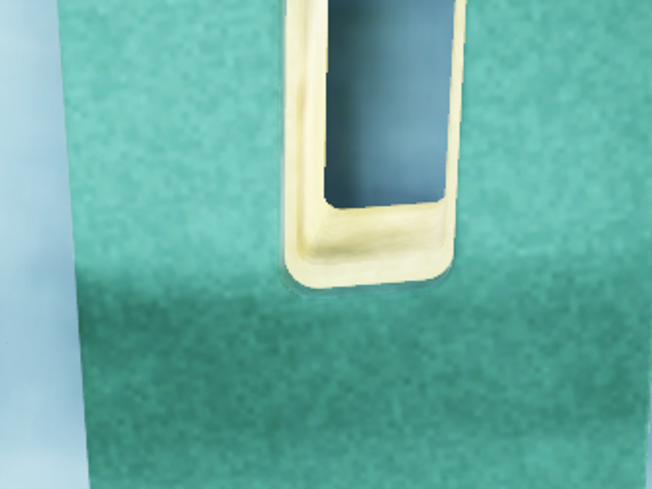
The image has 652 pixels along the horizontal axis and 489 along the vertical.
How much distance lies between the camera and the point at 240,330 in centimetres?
13.9

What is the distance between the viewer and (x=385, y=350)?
0.138m

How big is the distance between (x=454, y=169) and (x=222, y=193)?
0.028 meters

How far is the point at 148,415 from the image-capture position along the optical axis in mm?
143

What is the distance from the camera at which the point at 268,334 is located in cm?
13.9

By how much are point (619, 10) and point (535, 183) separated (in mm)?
23

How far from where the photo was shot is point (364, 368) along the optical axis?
0.139 metres

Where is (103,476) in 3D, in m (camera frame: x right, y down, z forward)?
(-0.028, 0.029, 0.146)

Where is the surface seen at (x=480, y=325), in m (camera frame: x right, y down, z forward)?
(0.019, 0.010, 0.137)

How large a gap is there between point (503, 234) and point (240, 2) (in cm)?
4.1

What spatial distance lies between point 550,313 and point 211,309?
41 millimetres

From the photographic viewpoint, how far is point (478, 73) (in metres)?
0.128

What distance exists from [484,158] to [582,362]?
29 millimetres

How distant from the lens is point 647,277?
133mm

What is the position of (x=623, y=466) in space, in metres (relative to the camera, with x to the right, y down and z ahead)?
(0.037, 0.028, 0.140)

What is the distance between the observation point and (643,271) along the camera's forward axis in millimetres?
133

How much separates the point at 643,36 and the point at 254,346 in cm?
6.0

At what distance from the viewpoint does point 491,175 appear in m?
0.131
